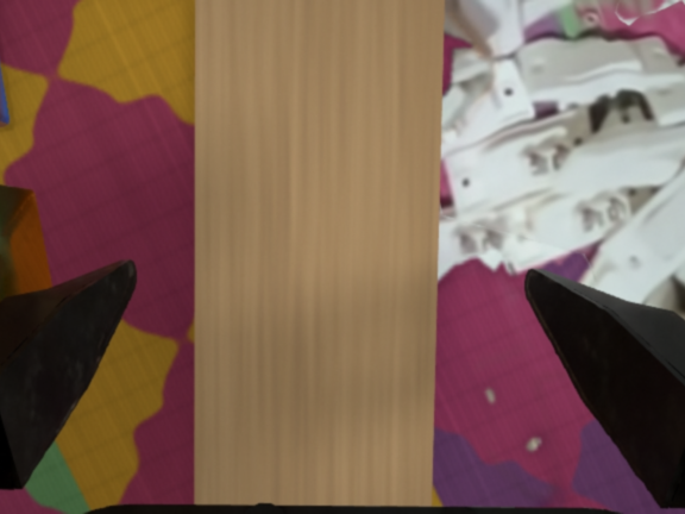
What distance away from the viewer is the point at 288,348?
16.2 cm

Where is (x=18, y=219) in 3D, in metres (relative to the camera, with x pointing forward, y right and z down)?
(0.177, -0.118, -0.014)

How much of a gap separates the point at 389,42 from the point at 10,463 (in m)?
0.145

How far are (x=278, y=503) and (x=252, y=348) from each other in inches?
2.04

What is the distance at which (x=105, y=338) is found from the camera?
108 millimetres

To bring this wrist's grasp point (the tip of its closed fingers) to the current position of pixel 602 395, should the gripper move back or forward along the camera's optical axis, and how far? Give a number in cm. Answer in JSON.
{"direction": "back", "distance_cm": 4.2}

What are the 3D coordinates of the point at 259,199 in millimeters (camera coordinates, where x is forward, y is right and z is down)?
(159, -26, -18)

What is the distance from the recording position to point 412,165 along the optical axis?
0.531 ft

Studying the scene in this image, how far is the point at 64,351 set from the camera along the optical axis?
0.090 meters

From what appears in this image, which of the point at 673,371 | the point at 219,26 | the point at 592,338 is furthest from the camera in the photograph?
the point at 219,26

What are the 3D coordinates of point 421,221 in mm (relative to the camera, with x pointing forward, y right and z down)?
(163, 25, -11)

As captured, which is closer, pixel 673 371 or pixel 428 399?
pixel 673 371

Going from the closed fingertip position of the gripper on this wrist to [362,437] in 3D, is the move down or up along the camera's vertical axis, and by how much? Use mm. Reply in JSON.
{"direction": "down", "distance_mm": 58}

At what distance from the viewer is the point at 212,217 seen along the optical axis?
15.9 centimetres

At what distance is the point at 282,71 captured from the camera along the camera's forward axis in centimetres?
15.8

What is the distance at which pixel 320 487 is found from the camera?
0.165 meters

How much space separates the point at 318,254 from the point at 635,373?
94mm

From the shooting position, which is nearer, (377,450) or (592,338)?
(592,338)

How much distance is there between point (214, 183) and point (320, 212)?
0.035 meters

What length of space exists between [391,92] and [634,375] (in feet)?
0.347

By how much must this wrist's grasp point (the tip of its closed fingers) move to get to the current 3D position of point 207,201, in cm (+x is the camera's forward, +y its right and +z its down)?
(1.8, -3.9, -1.7)

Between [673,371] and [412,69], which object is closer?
[673,371]

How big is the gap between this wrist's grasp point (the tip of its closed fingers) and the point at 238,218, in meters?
0.037

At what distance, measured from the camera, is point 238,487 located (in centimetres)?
16.4

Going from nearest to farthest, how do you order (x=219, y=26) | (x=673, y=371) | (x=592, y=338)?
(x=673, y=371) → (x=592, y=338) → (x=219, y=26)

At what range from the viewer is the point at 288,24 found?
157 millimetres
